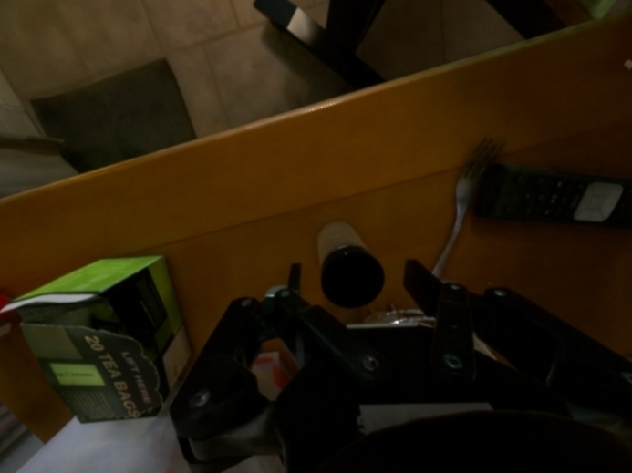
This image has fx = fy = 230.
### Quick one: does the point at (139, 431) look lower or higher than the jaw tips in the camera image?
lower

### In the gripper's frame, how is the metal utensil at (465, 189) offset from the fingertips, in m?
0.124 meters right / 0.050 meters up / 0.079 meters forward

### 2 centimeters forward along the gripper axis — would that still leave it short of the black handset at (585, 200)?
yes

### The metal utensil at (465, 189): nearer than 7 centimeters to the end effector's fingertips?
no

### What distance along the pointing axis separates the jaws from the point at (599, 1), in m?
about 0.187 meters

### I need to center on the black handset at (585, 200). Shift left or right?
right

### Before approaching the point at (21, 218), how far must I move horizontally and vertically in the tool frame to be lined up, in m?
0.319 meters left / 0.022 meters up

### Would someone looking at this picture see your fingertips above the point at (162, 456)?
yes

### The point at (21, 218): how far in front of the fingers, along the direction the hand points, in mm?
about 77 millimeters

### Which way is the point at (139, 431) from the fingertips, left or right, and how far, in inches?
8.2 inches left

